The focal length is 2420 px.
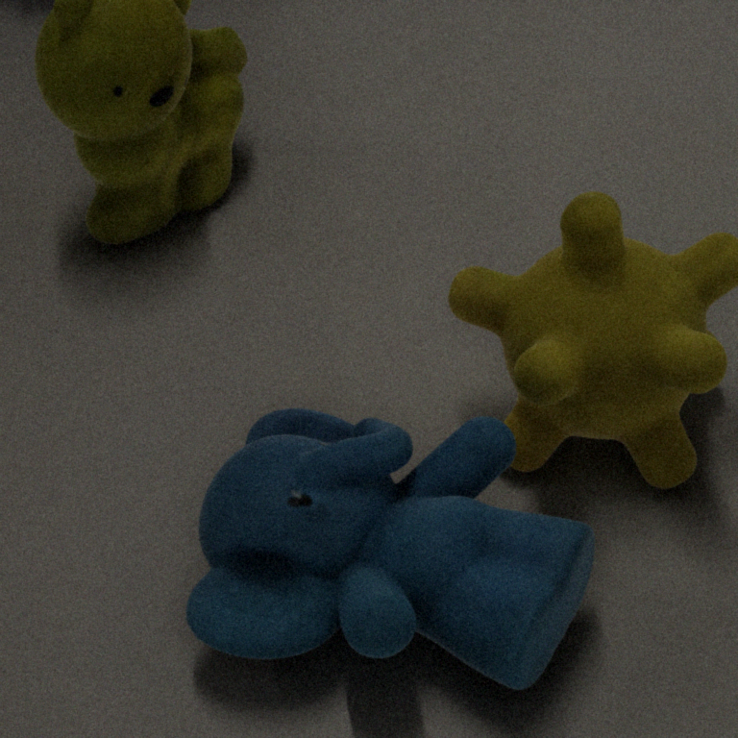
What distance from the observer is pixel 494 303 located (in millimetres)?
590

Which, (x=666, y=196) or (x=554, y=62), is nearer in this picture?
(x=666, y=196)

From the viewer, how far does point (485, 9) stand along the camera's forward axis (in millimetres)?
767

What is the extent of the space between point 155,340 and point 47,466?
0.054 m

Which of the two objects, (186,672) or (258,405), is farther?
(258,405)

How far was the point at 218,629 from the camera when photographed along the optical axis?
1.760 ft

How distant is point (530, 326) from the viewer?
579 mm

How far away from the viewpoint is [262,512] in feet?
1.785

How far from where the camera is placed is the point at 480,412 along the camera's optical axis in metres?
0.620

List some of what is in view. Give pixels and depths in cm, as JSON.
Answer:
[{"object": "yellow spiky toy", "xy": [596, 352], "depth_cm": 57.1}, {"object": "blue toy", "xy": [313, 494], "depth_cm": 54.6}]

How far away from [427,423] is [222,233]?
0.324 ft

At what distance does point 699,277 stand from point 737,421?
1.90 inches

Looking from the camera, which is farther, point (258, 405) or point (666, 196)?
point (666, 196)

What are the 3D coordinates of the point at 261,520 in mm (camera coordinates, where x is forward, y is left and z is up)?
(544, 24, -34)

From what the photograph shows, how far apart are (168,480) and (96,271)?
89mm

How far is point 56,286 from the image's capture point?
663 millimetres

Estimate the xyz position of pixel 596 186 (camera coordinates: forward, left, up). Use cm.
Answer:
(69.3, -6.5, 5.2)

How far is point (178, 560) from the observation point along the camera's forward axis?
1.906 feet
